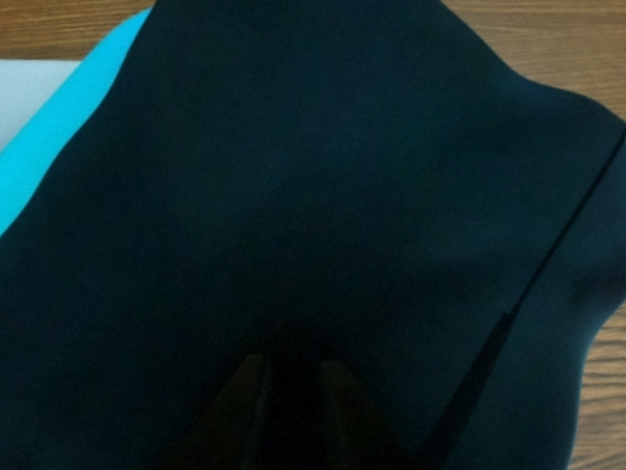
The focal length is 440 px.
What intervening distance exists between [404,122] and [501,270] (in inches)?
1.75

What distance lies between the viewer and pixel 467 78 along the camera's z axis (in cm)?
11.4

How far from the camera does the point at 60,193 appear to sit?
0.114 m

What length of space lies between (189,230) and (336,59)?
0.187 ft

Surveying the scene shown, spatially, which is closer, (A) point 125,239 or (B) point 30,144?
(A) point 125,239

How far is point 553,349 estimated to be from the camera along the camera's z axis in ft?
0.386

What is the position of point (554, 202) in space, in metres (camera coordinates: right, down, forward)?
(0.063, -0.009, 0.116)

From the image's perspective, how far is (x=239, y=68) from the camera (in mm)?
106

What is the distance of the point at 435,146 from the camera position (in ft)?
0.368

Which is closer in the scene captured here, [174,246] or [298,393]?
[298,393]

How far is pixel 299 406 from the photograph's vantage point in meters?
0.086

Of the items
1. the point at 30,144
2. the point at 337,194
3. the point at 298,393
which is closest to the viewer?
the point at 298,393

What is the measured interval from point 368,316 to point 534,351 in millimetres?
44

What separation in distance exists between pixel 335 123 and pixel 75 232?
0.073m

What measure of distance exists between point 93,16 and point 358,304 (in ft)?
0.962

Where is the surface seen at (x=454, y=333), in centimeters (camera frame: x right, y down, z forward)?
(3.3, 2.3, 10.5)

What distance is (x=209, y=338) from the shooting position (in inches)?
4.23

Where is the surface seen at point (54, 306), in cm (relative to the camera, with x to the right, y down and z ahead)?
(-7.0, 1.9, 11.9)

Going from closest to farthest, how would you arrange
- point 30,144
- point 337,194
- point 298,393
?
point 298,393, point 337,194, point 30,144

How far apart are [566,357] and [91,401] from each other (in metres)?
0.128

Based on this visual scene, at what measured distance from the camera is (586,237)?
119 mm

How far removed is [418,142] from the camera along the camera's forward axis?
0.366ft

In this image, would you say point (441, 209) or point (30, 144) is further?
point (30, 144)
